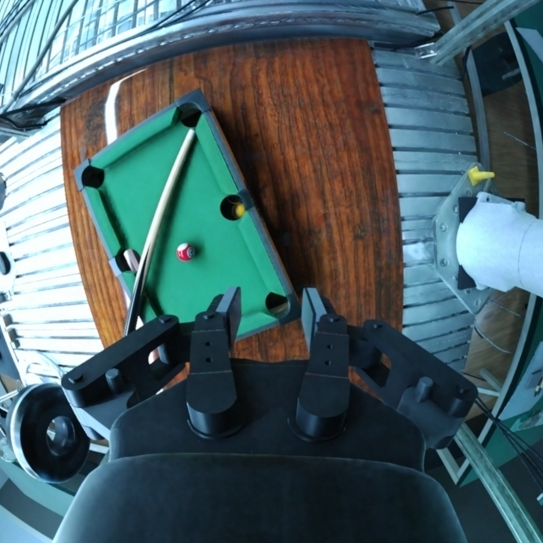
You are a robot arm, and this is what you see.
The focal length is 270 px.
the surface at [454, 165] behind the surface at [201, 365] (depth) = 0.309m.
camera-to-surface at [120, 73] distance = 0.348m.
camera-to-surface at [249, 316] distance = 0.369m.
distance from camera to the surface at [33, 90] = 0.270m.
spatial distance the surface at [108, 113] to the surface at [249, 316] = 0.439m.
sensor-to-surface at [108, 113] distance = 0.358m.
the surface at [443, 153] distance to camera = 0.376m.
